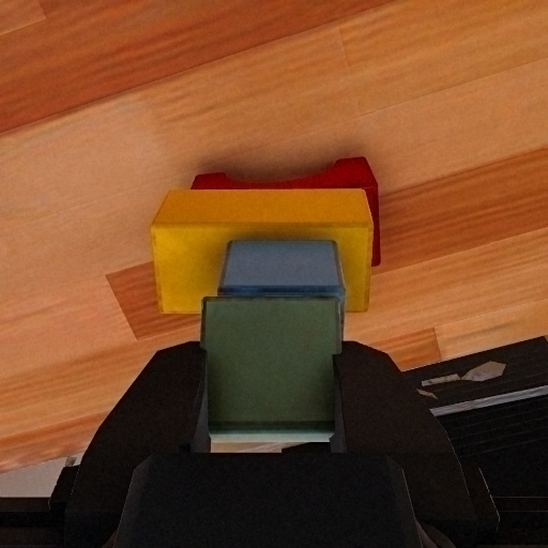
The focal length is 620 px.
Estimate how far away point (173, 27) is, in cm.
20.0
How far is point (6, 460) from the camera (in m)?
0.28
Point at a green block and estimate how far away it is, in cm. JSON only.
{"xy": [254, 344], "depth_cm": 13.0}
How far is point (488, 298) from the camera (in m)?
0.24
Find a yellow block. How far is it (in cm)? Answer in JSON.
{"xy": [200, 242], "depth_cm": 17.0}
